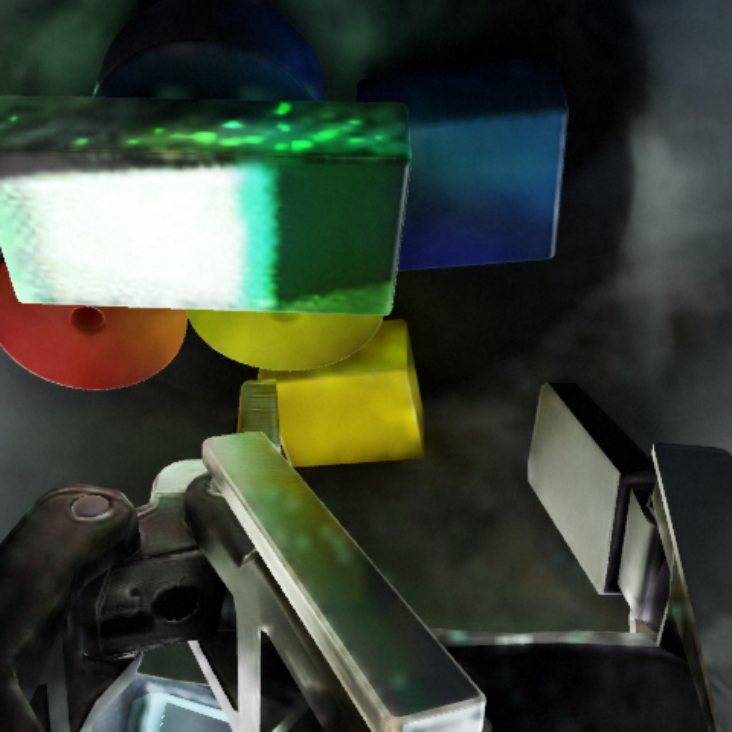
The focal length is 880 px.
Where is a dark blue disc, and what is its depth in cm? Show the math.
Location: (157, 61)
Edge pixels: (108, 47), (313, 51)
Apparent size = √((313 − 108)² + (51 − 47)²) = 205 px
True size ≈ 3.1 cm
Depth = focal length × true size ÷ apparent size = 880 × 3.1 ÷ 205 = 13.3 cm
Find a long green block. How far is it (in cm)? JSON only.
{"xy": [339, 202], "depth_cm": 12.2}
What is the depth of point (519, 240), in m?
0.14
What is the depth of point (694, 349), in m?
0.16
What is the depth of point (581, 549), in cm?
14.5
